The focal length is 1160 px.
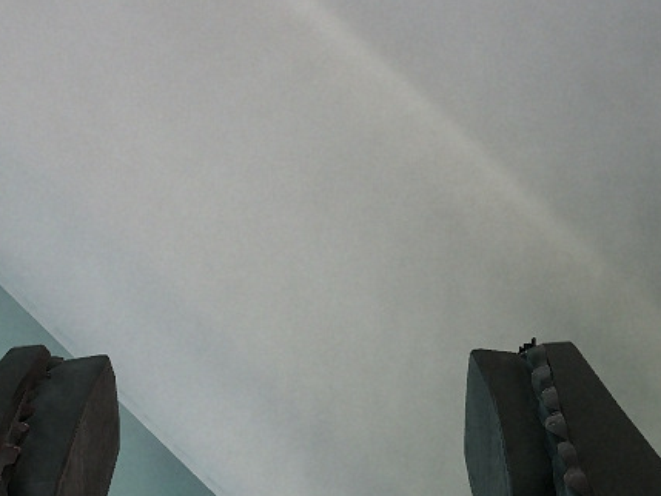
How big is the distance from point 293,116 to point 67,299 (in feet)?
0.36

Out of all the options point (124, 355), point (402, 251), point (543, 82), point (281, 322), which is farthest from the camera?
point (124, 355)

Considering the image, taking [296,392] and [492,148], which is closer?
[492,148]

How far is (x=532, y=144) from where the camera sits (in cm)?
30.6

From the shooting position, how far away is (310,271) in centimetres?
34.5

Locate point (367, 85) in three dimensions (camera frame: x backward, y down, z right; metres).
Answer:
(-0.319, -0.044, 0.010)

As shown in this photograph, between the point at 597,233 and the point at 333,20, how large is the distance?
0.298 feet

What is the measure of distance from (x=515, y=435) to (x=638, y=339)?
8.94 inches

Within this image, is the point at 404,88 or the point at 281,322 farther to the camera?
the point at 281,322

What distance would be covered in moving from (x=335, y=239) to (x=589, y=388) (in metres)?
0.24

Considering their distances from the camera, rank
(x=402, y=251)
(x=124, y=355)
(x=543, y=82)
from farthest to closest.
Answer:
(x=124, y=355) → (x=402, y=251) → (x=543, y=82)

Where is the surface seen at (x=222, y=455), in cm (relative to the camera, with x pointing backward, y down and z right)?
(-38.0, 6.8, -3.5)

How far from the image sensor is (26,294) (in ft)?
1.28

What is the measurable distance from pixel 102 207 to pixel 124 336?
44 millimetres

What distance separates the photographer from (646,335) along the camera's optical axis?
0.31 metres

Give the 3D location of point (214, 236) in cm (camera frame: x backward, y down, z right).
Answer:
(-35.4, -0.4, -3.5)

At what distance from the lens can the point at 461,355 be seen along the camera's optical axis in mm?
334

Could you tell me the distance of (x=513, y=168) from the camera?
12.20 inches

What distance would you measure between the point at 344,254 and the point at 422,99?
0.174ft

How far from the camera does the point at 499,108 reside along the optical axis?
0.31m

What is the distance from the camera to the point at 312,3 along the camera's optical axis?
0.32 metres

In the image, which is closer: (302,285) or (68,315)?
(302,285)

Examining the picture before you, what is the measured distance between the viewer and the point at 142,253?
0.37 metres
